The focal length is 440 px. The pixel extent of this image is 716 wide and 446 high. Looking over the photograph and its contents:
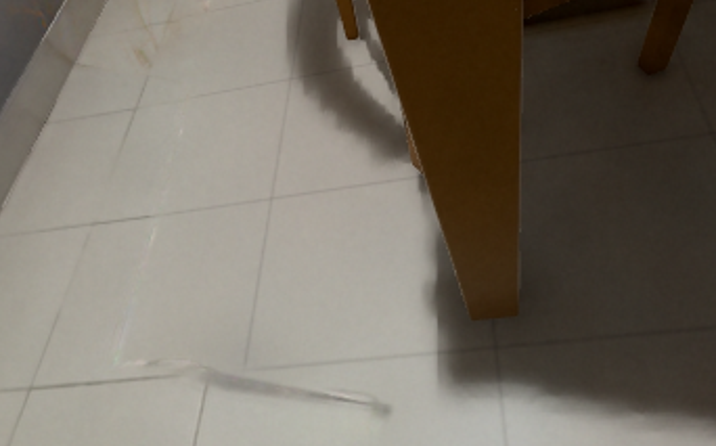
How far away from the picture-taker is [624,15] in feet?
2.48

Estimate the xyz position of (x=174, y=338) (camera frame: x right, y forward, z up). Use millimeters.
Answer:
(-271, 731, -181)

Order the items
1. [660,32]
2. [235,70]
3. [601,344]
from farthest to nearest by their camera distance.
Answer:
1. [235,70]
2. [660,32]
3. [601,344]

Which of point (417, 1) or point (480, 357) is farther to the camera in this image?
point (480, 357)

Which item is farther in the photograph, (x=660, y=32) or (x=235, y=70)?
(x=235, y=70)

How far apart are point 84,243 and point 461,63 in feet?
2.88

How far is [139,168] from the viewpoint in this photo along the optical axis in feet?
3.14

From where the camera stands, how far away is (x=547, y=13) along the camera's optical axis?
0.82 m

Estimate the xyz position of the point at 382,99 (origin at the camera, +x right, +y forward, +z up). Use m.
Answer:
(0.059, 0.845, 0.235)

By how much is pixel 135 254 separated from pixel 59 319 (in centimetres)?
15.4

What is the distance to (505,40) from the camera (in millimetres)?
201

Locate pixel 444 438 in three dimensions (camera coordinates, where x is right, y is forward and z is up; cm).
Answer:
(11.4, 52.4, -26.9)

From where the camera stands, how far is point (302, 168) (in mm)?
822

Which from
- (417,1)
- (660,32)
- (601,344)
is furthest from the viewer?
(660,32)

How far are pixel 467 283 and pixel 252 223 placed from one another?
1.476 ft

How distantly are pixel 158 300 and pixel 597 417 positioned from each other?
2.245 ft

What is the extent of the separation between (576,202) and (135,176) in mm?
830

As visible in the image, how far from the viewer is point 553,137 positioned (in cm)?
68.1

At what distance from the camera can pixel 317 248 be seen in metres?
0.73

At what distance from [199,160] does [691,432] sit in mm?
904

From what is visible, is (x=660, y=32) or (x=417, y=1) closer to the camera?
(x=417, y=1)

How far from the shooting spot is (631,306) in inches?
20.41

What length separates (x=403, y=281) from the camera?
2.121 ft
